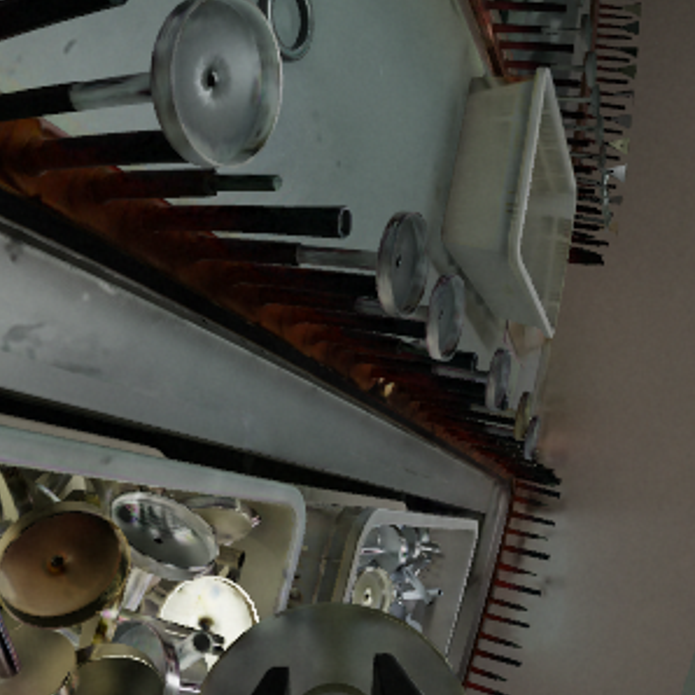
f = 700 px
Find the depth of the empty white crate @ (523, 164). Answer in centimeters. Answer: Depth: 102.5 cm.
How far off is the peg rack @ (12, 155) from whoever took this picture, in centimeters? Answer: The peg rack @ (12, 155) sits about 33.6 cm away.
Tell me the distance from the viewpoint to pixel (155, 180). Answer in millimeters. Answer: That's 373 mm.
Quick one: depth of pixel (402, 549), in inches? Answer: Approximately 31.2 in.
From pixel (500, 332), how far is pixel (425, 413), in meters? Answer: That's roughly 0.587 m.
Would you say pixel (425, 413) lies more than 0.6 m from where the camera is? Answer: Yep
